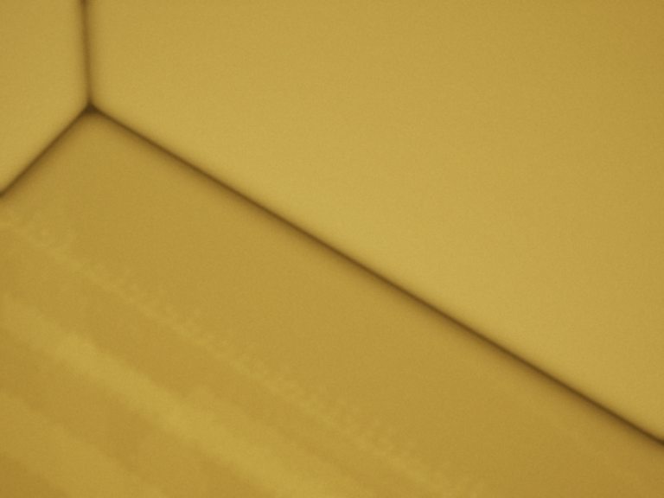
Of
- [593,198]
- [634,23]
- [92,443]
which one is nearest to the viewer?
[634,23]

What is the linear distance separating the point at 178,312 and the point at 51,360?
0.025 meters

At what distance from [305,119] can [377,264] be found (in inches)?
1.34

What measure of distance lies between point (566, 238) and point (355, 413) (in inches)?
2.11

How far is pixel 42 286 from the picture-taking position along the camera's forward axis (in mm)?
489

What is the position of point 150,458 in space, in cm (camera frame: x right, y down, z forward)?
(-3.2, 3.7, 46.9)

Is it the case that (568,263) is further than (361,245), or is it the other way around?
(361,245)

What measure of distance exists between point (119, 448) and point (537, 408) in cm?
7.5

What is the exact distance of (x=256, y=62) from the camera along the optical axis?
470mm

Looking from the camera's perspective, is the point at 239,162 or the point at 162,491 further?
the point at 239,162

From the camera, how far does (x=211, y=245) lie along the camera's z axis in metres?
0.496

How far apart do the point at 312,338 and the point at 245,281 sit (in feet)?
0.057

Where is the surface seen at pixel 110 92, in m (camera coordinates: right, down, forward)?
(-0.042, -0.030, 0.507)

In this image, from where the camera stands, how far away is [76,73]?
1.651ft

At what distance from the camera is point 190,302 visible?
0.489m

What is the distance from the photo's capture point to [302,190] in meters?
0.490

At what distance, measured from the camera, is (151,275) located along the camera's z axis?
49.2 centimetres

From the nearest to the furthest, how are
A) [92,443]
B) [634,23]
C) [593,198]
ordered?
[634,23] → [593,198] → [92,443]

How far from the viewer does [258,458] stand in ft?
1.541

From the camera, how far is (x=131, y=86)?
0.501 m

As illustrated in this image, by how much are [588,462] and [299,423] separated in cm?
5.1

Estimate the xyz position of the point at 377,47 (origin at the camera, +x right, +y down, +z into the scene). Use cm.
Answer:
(0.8, -3.3, 44.5)

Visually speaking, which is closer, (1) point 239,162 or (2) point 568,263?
(2) point 568,263
